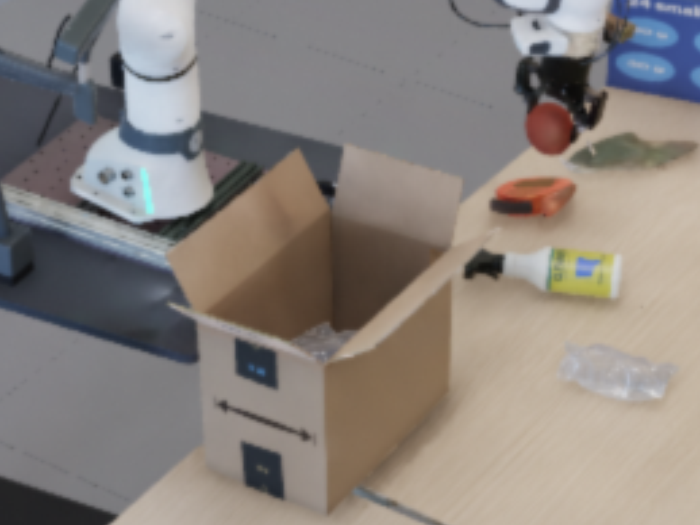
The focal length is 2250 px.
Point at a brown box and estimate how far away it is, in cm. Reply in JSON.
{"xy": [371, 239], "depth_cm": 329.5}
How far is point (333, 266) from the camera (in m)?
3.364
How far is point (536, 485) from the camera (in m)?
3.205
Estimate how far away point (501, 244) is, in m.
3.692
